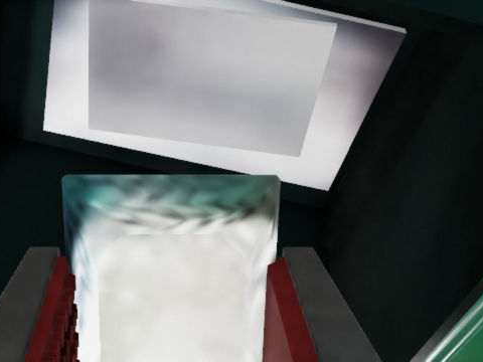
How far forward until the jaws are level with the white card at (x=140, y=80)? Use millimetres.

I'd say 79 millimetres.

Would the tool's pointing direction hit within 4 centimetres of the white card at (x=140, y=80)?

yes

